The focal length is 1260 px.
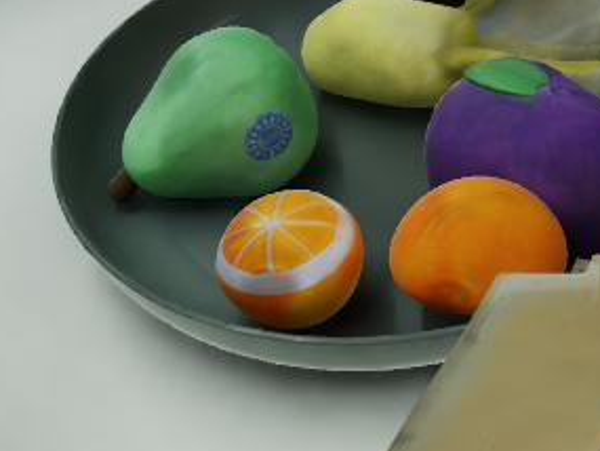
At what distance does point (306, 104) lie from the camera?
0.489m

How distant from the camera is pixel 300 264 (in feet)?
1.378

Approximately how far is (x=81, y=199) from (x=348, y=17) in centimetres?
13.1

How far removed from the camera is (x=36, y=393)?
452 mm

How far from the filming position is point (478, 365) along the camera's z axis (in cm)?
28.6

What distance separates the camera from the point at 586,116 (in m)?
0.433

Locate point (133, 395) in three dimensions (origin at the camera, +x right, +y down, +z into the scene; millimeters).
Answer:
(-59, 61, 447)

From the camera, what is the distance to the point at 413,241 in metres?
0.417

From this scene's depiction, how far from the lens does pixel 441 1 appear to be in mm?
477

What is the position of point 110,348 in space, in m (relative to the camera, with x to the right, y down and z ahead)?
(-0.070, 0.046, 0.464)

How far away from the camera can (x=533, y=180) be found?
0.428 m
